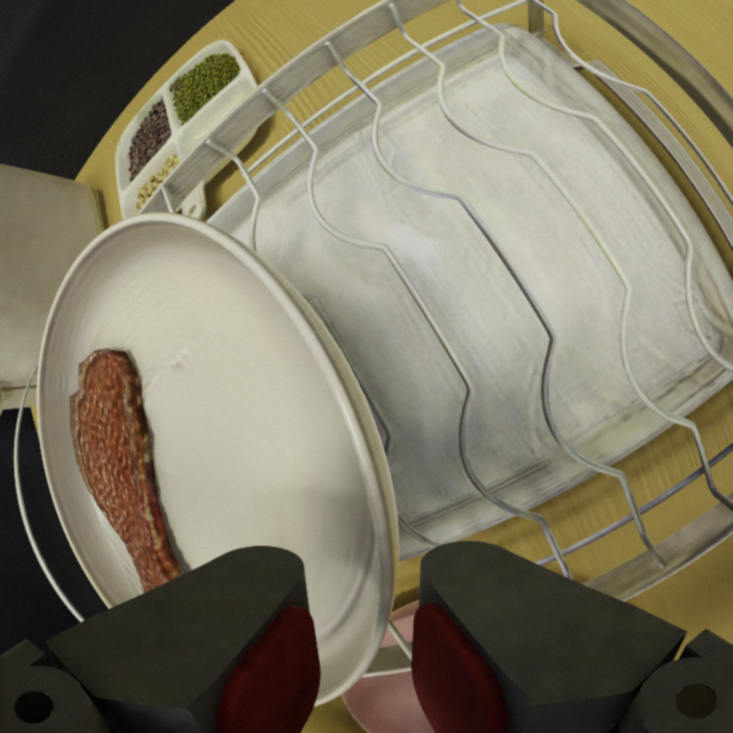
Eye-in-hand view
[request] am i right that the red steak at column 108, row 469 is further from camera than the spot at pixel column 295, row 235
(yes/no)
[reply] no
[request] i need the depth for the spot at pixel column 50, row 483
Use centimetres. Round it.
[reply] 15 centimeters
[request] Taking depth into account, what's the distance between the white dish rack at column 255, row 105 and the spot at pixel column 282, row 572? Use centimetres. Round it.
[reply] 18 centimeters
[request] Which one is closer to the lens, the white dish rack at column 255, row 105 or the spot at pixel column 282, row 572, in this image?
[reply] the spot at pixel column 282, row 572
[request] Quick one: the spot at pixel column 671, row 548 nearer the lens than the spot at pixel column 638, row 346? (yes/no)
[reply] yes
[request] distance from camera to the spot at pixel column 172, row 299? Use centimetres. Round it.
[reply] 14 centimeters
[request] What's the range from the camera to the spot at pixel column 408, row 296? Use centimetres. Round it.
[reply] 18 centimeters
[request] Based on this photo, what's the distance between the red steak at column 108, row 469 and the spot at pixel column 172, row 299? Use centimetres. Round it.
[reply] 10 centimeters
